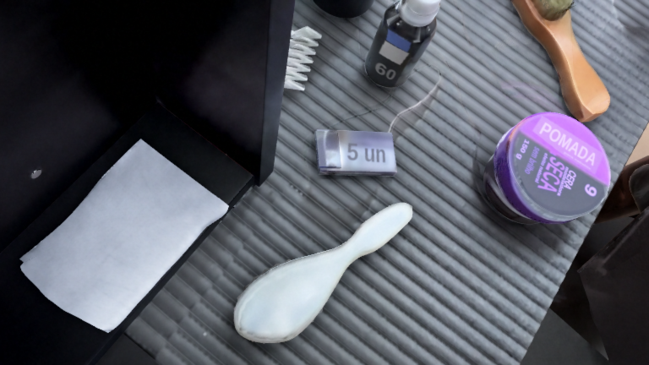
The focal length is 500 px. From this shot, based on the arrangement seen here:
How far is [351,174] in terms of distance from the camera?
0.356m

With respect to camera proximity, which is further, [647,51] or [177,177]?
[647,51]

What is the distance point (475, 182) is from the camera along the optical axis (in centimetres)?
37.3

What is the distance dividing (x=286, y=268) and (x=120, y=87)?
143 mm

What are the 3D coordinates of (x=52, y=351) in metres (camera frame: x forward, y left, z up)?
(0.282, 0.152, -0.095)

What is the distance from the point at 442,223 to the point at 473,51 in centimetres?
14.9

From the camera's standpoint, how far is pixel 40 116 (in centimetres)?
24.6

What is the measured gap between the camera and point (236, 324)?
28.3 cm

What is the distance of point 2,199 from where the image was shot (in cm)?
26.4

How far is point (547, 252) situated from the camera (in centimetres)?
36.5

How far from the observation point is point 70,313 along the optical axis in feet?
0.951

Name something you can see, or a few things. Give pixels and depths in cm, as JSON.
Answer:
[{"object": "small bottle", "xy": [392, 68], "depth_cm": 35.5}, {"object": "purple blade pack", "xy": [367, 155], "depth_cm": 35.5}, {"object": "white handled brush", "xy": [274, 304], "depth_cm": 29.4}, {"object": "white clipper guard", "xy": [302, 38], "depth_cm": 37.0}, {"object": "wooden bristle brush", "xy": [550, 18], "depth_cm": 40.6}]

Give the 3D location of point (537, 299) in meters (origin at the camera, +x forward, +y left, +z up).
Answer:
(0.353, -0.149, -0.082)

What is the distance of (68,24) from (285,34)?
0.102m

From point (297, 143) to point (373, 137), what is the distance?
0.054 m

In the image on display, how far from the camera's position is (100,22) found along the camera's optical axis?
0.239m

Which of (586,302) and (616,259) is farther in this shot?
(586,302)
